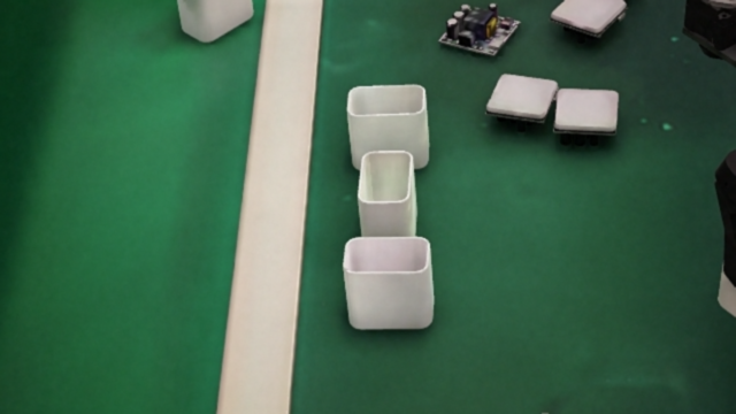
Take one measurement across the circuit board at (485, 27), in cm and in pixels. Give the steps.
Real size ≈ 4.0 cm
Edge pixels: (450, 19), (511, 34)
Size in pixels = sqrt((511 - 450)^2 + (34 - 19)^2) = 63 px
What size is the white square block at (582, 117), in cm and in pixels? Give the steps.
Real size ≈ 3.6 cm
Edge pixels: (554, 116), (616, 119)
Size in pixels = sqrt((616 - 554)^2 + (119 - 116)^2) = 62 px
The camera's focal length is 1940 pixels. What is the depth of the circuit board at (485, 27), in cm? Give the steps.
Depth = focal length * real size / size in pixels = 1940 * 4.0 / 63 = 123.2 cm
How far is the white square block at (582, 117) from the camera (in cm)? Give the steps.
Depth = focal length * real size / size in pixels = 1940 * 3.6 / 62 = 112.6 cm
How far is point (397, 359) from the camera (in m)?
1.03
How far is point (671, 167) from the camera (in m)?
1.13
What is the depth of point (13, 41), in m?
1.28
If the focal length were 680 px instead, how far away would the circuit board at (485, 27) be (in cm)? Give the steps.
Depth = focal length * real size / size in pixels = 680 * 4.0 / 63 = 43.2 cm
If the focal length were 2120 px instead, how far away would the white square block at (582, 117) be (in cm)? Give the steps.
Depth = focal length * real size / size in pixels = 2120 * 3.6 / 62 = 123.1 cm
